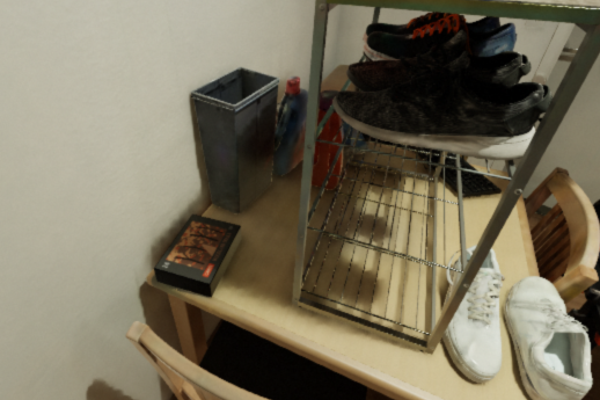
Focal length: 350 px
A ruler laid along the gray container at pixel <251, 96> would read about 16.2 inches.
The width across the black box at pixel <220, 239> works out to 5.9 inches.
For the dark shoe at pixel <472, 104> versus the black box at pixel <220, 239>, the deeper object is the black box.
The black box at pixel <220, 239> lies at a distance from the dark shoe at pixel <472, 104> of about 24.5 inches.
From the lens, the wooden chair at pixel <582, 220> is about 34.6 inches away.
